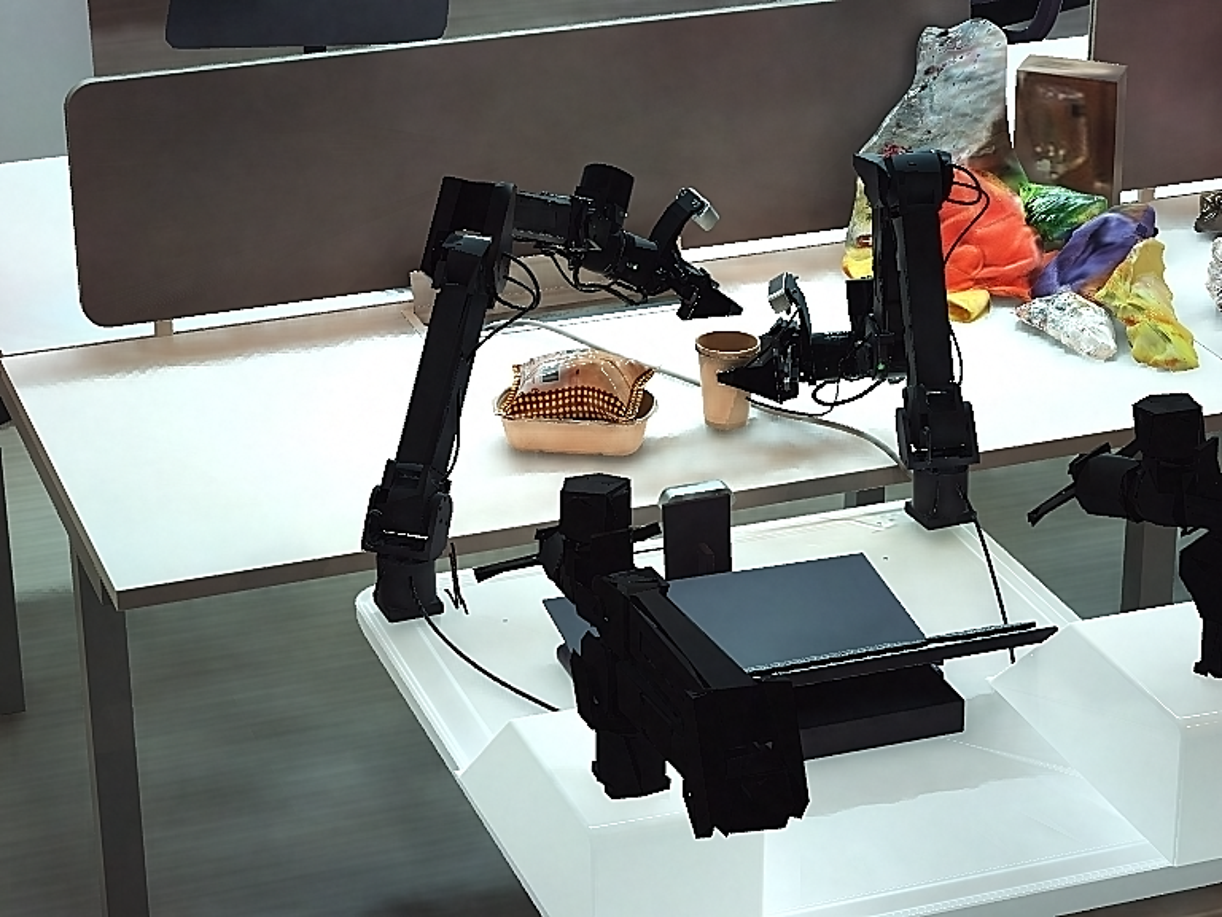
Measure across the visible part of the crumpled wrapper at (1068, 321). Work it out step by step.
Real size: about 6.4 cm
Opposite edges: (1058, 340), (1082, 297)
Size in pixels = sqrt((1082 - 1058)^2 + (340 - 297)^2) = 49 px
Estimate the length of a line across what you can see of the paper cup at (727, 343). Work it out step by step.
Real size: about 7.6 cm
Opposite edges: (695, 343), (760, 343)
Size in pixels = 760 - 695 = 65 px
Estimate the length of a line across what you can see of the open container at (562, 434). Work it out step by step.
Real size: about 16.4 cm
Opposite edges: (510, 444), (647, 420)
Size in pixels = sqrt((647 - 510)^2 + (444 - 420)^2) = 139 px
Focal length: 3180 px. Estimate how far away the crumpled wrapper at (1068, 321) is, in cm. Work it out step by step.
Distance from the camera = focal length * real size / size in pixels = 3180 * 6.4 / 49 = 415.3 cm
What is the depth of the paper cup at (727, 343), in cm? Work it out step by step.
Distance from the camera = focal length * real size / size in pixels = 3180 * 7.6 / 65 = 371.8 cm
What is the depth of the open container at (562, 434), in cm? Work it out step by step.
Distance from the camera = focal length * real size / size in pixels = 3180 * 16.4 / 139 = 375.2 cm
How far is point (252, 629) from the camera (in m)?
4.918
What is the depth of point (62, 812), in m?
4.412
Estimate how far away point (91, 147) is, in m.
3.892
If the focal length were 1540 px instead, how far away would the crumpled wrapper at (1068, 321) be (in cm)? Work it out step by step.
Distance from the camera = focal length * real size / size in pixels = 1540 * 6.4 / 49 = 201.1 cm
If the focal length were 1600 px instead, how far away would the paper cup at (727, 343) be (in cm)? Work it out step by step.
Distance from the camera = focal length * real size / size in pixels = 1600 * 7.6 / 65 = 187.1 cm
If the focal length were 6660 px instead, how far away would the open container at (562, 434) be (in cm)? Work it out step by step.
Distance from the camera = focal length * real size / size in pixels = 6660 * 16.4 / 139 = 785.8 cm
